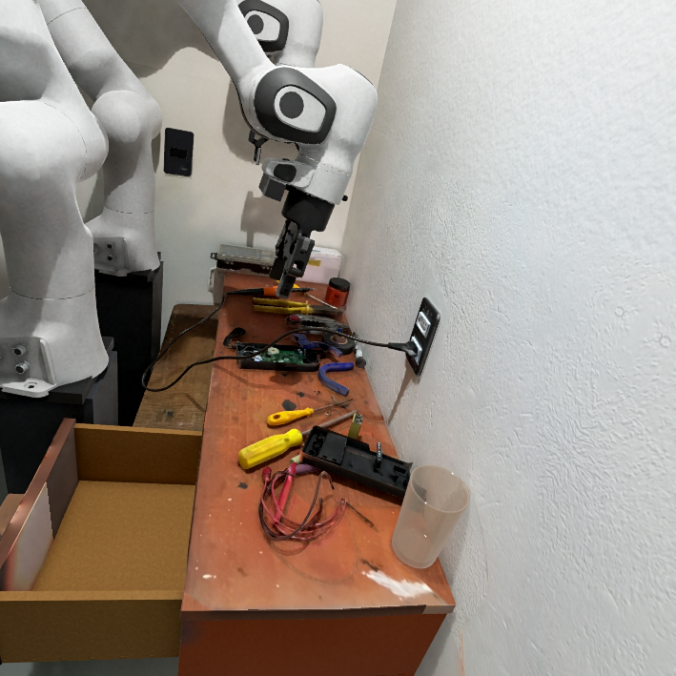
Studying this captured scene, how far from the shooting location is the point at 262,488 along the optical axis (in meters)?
0.617

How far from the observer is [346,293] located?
1173 millimetres

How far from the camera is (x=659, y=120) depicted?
34.3 centimetres

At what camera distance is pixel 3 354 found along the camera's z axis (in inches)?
25.60

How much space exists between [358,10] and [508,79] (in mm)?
698

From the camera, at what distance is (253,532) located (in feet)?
1.824

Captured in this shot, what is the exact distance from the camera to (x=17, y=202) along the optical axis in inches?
20.18

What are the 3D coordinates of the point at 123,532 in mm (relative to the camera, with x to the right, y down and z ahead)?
(-312, 282, 662)

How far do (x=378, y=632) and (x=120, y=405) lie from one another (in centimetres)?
97.3

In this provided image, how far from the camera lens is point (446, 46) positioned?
2.441ft

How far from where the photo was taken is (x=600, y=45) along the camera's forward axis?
1.342 feet

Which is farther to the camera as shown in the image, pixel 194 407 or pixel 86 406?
pixel 194 407

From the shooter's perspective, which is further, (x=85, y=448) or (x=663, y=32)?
(x=85, y=448)

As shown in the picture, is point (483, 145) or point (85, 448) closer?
point (483, 145)

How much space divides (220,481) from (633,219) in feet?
1.778

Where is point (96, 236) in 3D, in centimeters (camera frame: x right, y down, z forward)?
(-55.3, -23.2, 103.0)

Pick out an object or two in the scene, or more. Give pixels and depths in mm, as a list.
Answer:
- black meter case [384,479]: 661 mm
- drinking cup [446,503]: 571 mm
- storage case [229,263]: 1209 mm

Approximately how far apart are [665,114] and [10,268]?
2.434 feet
